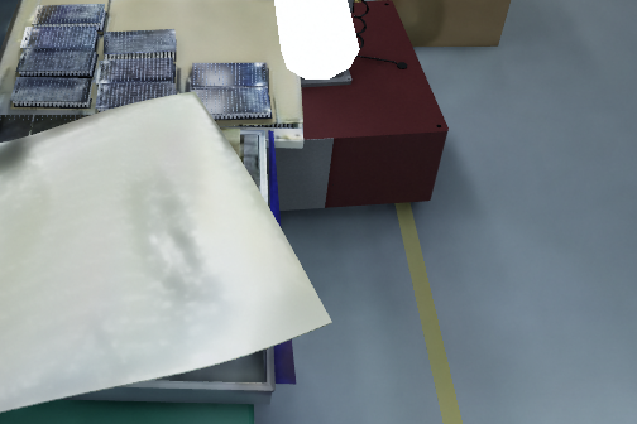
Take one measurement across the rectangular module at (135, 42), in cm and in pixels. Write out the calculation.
True size ≈ 13.3 cm
Opposite edges: (103, 44), (175, 41)
Size in pixels = √((175 − 103)² + (44 − 41)²) = 72 px
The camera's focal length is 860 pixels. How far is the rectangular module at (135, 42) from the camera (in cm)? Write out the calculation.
Distance from the camera = focal length × true size / size in pixels = 860 × 13.3 / 72 = 158.9 cm
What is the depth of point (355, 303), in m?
2.121
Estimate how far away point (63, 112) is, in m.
1.492
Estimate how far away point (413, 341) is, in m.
2.039
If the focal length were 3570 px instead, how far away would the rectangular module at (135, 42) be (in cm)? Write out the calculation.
Distance from the camera = focal length × true size / size in pixels = 3570 × 13.3 / 72 = 659.5 cm
